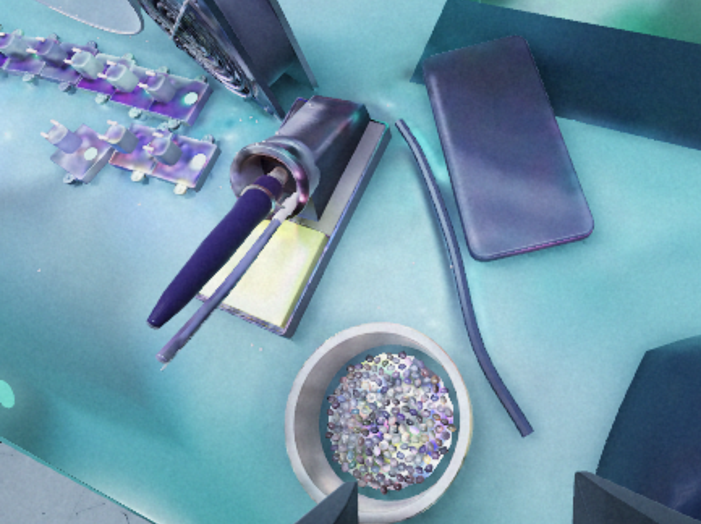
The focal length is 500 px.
the purple module located at (130, 149) in-plane TCP correction = 21 cm left, then 8 cm up.
alignment offset from the gripper axis to the phone located at (484, 99) = 4 cm right, then 12 cm up.
wrist-cam vertical offset from the tool axis to the soldering station located at (327, 143) = 8 cm up.
fingertips to the purple module located at (130, 149) along approach axis = 26 cm.
required lateral move for the cylinder located at (301, 431) = Left.
tool tip to the soldering iron located at (186, 282) = 15 cm.
measured fingertip distance to point (378, 2) = 37 cm.
side shift to align with the soldering station located at (327, 143) = 6 cm left.
